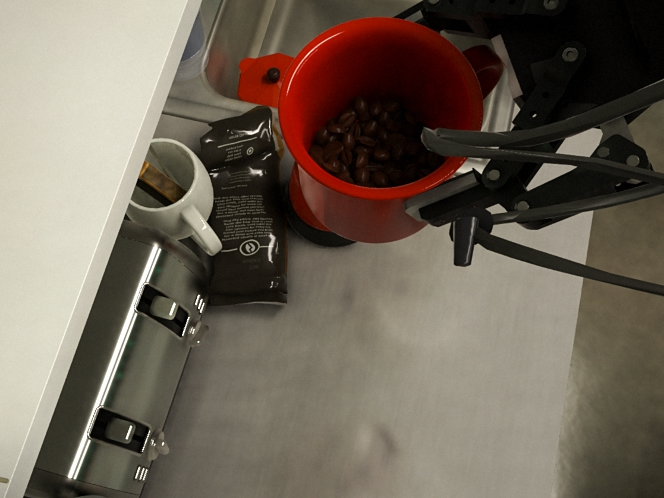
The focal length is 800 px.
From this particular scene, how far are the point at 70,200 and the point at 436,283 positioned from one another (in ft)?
1.867

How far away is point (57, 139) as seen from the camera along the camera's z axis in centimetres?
41.2

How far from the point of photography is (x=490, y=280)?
0.908 metres

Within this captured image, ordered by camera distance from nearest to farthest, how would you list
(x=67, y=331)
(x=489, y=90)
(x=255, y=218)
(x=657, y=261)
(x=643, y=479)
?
1. (x=67, y=331)
2. (x=489, y=90)
3. (x=255, y=218)
4. (x=643, y=479)
5. (x=657, y=261)

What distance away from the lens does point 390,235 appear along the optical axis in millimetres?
402

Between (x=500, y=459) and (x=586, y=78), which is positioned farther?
(x=500, y=459)

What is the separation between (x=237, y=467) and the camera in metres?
0.846

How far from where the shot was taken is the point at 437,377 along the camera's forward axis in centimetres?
87.2

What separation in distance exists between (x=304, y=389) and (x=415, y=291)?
0.542ft

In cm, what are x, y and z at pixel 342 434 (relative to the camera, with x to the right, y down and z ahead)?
(1.1, 19.6, 85.5)

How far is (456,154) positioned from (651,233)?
1825 millimetres

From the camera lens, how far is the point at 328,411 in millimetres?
863

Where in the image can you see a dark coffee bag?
(248, 137)

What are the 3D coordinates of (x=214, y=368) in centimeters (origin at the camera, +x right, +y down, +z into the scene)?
(-12.9, 13.1, 88.2)

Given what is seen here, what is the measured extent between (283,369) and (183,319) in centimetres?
13.3

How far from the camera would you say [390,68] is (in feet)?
1.297

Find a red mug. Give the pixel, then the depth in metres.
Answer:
(337,126), 0.414 metres

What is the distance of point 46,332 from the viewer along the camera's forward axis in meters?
0.378

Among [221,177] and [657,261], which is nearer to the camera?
[221,177]
